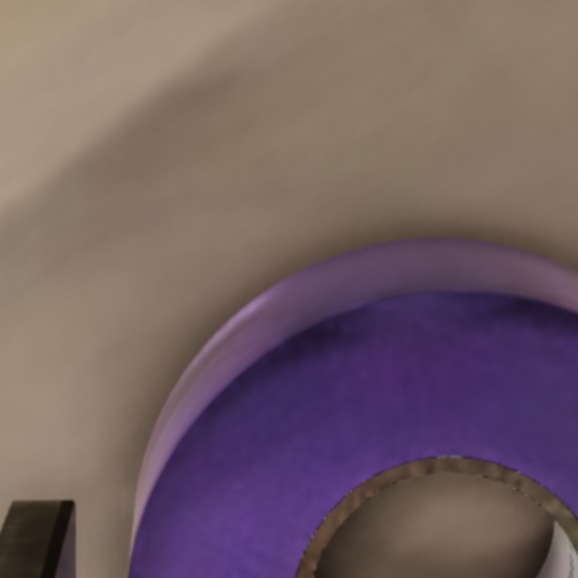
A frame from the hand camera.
- Tell me the distance from the camera to the spot at (x=134, y=183). Give it in millimeters. Use a full sentence.
- The spot at (x=134, y=183) lies at roughly 161 mm from the camera.
- how far away is the spot at (x=126, y=34) from the camera in this shot
Give it in millimeters. Use a full sentence.
- The spot at (x=126, y=34) is at a depth of 156 mm.
- Distance of the spot at (x=160, y=236) relative to the spot at (x=126, y=34)? Give it in millimeters. Reply in plain English.
- Straight-line distance, the spot at (x=126, y=34) to the spot at (x=160, y=236): 24 mm.
- Please report the distance between the lens and the spot at (x=160, y=236). Give it in millimeters. Use a full sentence.
- The depth at the spot at (x=160, y=236) is 162 mm.
- How far does the camera sit from the spot at (x=370, y=278)? Give it in millimeters. Use a full sentence.
- The spot at (x=370, y=278) has a depth from the camera of 151 mm.
- I want to know how far the spot at (x=333, y=309) is from the camera. Give it in millimeters. Use a full sentence.
- Measured from the camera, the spot at (x=333, y=309) is 146 mm away.
